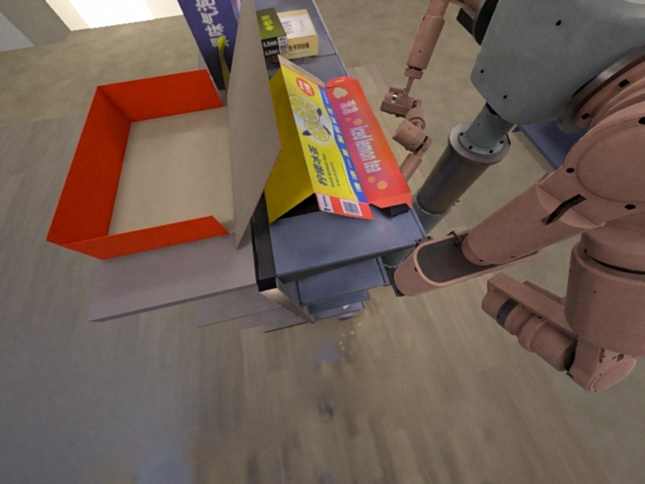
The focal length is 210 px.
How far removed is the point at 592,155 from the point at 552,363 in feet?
0.938

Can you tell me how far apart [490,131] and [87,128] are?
0.996m

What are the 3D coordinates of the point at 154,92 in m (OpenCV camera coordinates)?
(-0.417, -0.369, 0.528)

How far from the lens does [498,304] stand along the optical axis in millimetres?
331

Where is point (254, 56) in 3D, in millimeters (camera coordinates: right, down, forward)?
(-107, -293, 337)

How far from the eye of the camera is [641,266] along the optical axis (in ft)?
0.488

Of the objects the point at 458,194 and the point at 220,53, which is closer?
the point at 220,53

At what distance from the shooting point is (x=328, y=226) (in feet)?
1.434

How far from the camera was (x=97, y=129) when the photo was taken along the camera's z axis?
18.37 inches

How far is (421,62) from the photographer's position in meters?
0.709

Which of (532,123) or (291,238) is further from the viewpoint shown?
(532,123)

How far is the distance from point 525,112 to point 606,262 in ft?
1.644

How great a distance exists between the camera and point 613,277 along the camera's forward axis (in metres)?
0.162

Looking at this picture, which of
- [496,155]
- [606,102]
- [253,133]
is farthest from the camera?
[496,155]

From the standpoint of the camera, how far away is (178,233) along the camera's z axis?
39.2 cm

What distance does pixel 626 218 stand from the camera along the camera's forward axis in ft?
0.509

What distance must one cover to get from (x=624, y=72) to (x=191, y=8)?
2.716 ft
